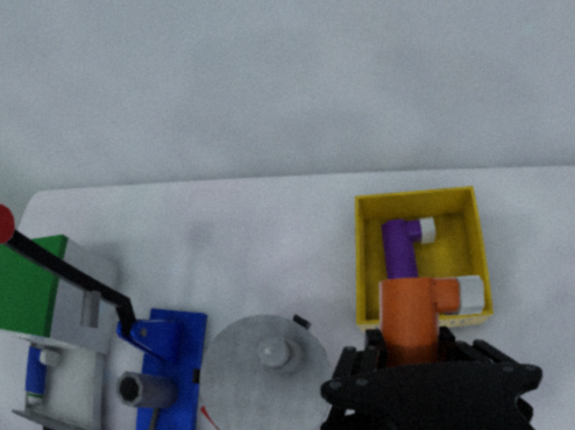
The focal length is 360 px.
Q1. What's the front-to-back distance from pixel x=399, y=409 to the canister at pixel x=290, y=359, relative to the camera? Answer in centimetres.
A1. The canister at pixel x=290, y=359 is farther by 11.7cm.

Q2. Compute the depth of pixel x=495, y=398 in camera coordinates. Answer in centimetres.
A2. I'd say 10.0cm.

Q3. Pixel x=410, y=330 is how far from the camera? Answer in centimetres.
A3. Approximately 16.6cm.

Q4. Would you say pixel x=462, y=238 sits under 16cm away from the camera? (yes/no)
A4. no

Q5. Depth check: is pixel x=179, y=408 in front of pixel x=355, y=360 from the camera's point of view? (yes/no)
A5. no

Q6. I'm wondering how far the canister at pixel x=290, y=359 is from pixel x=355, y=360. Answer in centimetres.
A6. Close to 7.7cm.

